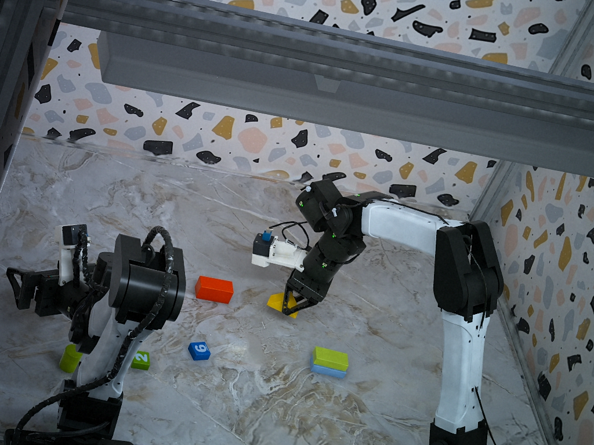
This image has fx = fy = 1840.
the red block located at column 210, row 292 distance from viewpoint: 10.2 ft
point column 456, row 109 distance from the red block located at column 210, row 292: 3.7 ft
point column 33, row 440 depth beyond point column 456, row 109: 2.1 ft
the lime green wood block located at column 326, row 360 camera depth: 10.1 ft
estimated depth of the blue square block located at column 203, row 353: 9.8 ft
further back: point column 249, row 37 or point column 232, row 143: point column 232, row 143
